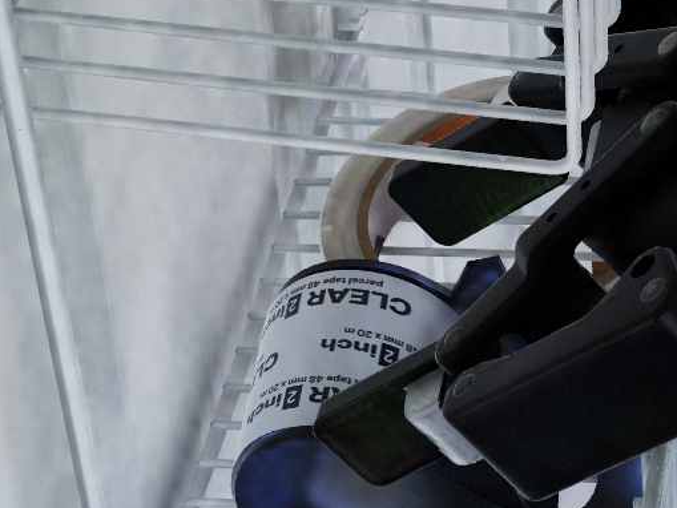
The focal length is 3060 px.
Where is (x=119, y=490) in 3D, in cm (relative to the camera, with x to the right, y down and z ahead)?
(-5.0, 5.4, 70.1)

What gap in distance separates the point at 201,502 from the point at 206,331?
0.050 m

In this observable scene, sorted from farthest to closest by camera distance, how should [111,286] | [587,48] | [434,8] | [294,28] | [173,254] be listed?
[294,28] → [173,254] → [111,286] → [434,8] → [587,48]

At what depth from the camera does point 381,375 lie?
0.624m

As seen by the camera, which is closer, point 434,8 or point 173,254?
point 434,8

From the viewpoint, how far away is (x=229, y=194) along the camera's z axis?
0.766 meters

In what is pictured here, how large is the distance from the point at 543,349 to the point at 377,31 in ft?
1.147

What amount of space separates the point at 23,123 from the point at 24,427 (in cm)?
11.9

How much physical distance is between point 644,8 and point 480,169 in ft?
0.167

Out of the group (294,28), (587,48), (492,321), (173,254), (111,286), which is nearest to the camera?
(587,48)

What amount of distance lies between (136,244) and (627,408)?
0.155 metres

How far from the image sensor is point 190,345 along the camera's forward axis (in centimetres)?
74.0

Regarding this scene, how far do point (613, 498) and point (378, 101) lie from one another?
0.208 m

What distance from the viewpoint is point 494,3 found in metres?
1.141

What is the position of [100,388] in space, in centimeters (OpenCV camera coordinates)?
(-5.3, 3.0, 68.0)

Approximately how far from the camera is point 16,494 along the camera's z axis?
1.978 feet

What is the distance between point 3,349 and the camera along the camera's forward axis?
23.14 inches

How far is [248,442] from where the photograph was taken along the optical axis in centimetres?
67.5

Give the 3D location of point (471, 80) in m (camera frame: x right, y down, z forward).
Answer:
(0.048, -0.063, 1.105)

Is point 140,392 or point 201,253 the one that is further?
point 201,253

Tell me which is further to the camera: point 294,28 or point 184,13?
point 294,28

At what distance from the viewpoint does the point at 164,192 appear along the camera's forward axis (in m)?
0.706

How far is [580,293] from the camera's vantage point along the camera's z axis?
0.602 meters
